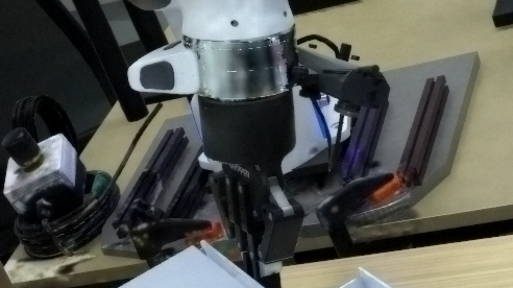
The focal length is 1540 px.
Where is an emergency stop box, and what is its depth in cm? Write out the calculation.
Pixel: (41, 172)
Endpoints: (6, 176), (86, 175)
Size in the image = √((86 − 6)² + (176 − 175)²) = 80 px
Real size ≈ 9.6 cm
Depth = focal length × real size / size in the image = 1540 × 9.6 / 80 = 184.8 cm
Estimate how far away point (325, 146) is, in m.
1.73
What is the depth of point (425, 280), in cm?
146.8
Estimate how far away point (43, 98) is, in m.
1.92
